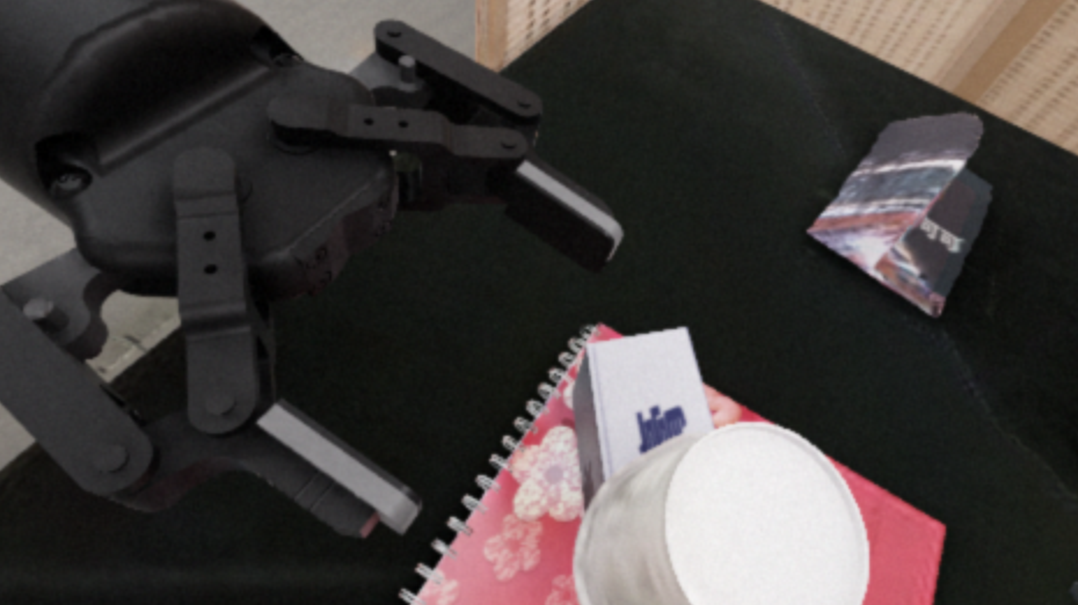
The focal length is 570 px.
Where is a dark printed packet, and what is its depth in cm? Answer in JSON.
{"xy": [916, 209], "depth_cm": 32.9}
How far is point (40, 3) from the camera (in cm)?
12.6
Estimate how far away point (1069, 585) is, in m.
0.295
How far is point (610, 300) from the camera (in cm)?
33.6
